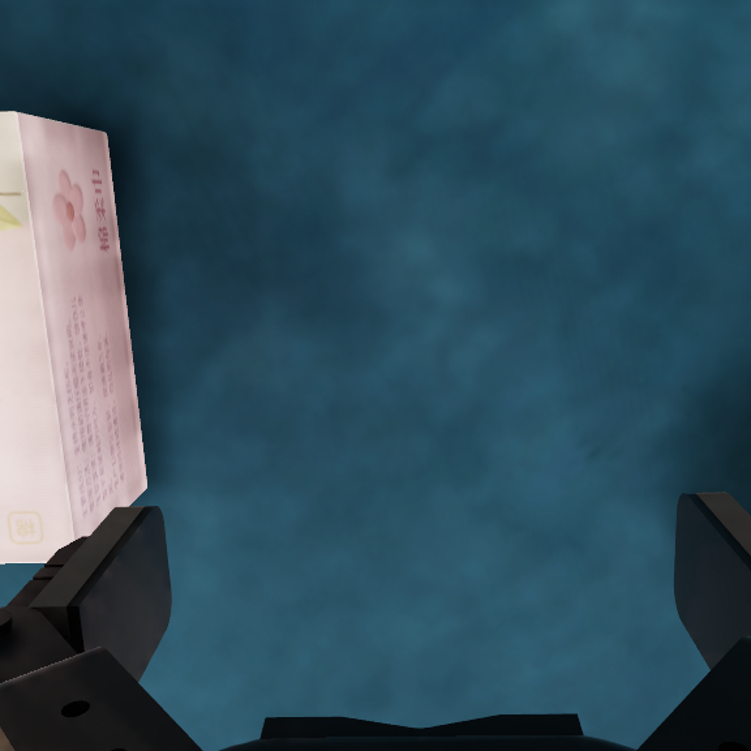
To get pixel column 430, row 698 straight ahead of the gripper, up or down in its camera view?
down

Sideways, where's pixel column 192, row 235 compared to the fingertips in m? Leave out the unit. Use signs: + is left.
0.058

What is the distance between the camera and pixel column 441, row 77 in m? Leave out the unit.
0.215

How far does the hand have to reach forward to get level with pixel column 430, row 698 in m? Leave out the unit.
0.079

Tell me how far into the scene pixel column 192, row 235 sits, measured from the camera. Give it in m. Leave out the unit.
0.225

How far left or right should I steer the arm to line up with pixel column 430, row 698 in m? Leave out the unit. Positive means left.
-0.005

What's the sideways correction so the jaws line up with pixel column 441, row 77 in m? Leave out the unit. Count left as positive.
-0.005

